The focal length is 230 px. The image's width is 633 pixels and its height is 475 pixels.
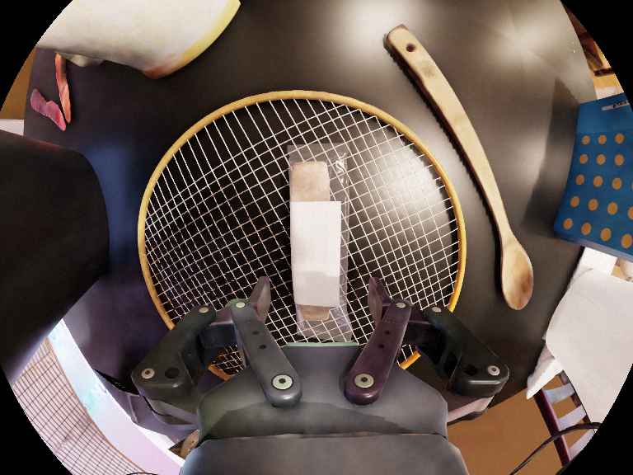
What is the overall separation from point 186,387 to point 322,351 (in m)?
0.053

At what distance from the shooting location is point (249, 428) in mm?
49

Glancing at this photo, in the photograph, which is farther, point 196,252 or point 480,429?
point 480,429

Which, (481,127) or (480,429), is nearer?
(481,127)

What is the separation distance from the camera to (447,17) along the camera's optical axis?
0.125 m

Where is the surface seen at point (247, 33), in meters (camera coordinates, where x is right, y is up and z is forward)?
(-0.057, 0.169, 0.136)

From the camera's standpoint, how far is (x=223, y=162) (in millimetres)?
160

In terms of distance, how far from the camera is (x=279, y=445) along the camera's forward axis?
27 millimetres

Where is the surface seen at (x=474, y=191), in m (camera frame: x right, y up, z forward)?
(0.137, 0.040, 0.169)

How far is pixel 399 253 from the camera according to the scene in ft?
0.602

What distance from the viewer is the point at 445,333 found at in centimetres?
8.9

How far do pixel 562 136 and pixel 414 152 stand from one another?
0.222 m

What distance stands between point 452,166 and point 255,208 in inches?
6.37

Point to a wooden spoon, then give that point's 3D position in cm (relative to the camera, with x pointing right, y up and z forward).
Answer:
(457,126), at (11.1, 8.7, 14.6)

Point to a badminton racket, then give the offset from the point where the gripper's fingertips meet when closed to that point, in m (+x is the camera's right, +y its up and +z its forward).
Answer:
[300, 95], offset (-0.013, 0.135, -0.019)

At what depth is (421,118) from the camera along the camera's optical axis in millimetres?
155

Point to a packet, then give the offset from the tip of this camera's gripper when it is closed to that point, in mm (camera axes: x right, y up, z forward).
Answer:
[325,179], offset (3, 71, -21)

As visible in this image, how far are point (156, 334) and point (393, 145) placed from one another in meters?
0.308

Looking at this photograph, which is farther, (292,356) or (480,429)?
(480,429)

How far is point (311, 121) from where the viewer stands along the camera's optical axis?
158mm
